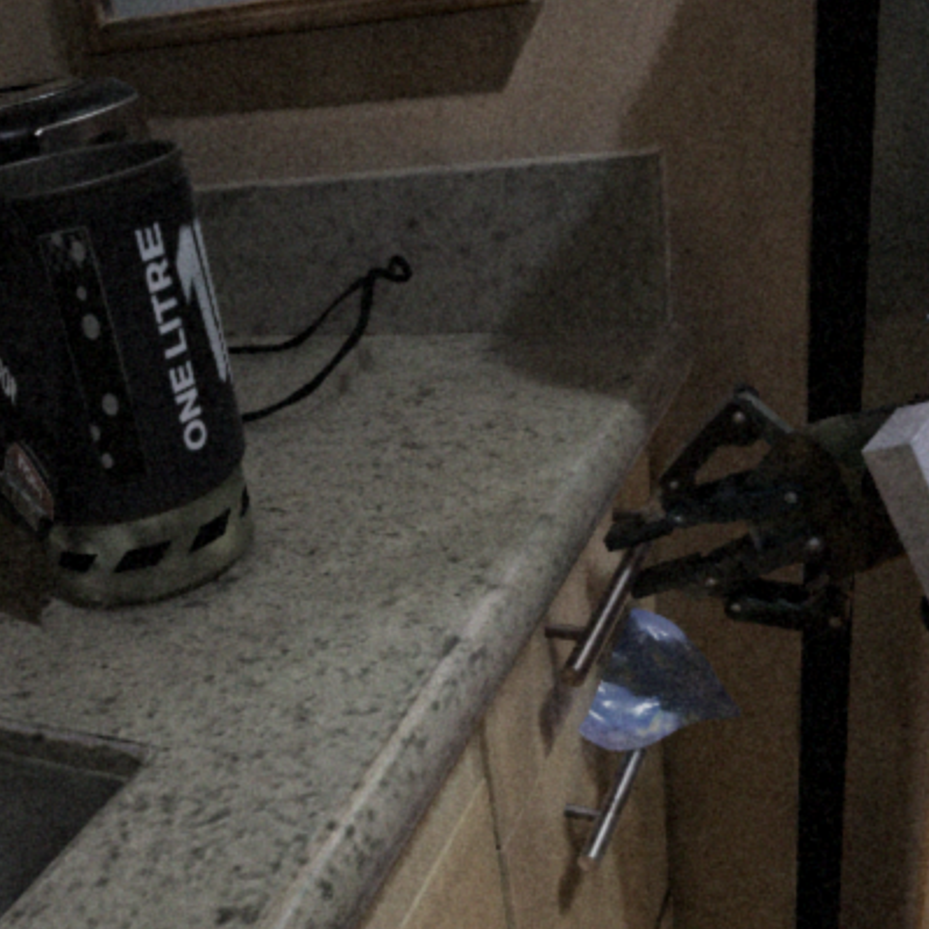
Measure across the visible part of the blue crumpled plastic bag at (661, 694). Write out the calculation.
True size ~ 7.0 cm
Edge pixels: (605, 669), (716, 719)
Apparent size = sqrt((716 - 605)**2 + (719 - 669)**2) = 122 px
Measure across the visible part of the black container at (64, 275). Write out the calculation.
True size ~ 20.0 cm
Edge pixels: (46, 156), (145, 602)
Apparent size = sqrt((145 - 46)**2 + (602 - 156)**2) = 457 px
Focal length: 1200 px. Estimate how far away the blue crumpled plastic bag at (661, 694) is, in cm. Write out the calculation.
Distance = focal length * true size / apparent size = 1200 * 7.0 / 122 = 68.9 cm
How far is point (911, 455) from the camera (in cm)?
45.2
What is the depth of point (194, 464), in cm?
50.0
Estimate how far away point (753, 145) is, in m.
0.66
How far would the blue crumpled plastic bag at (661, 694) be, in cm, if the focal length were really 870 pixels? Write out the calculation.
Distance = focal length * true size / apparent size = 870 * 7.0 / 122 = 49.9 cm
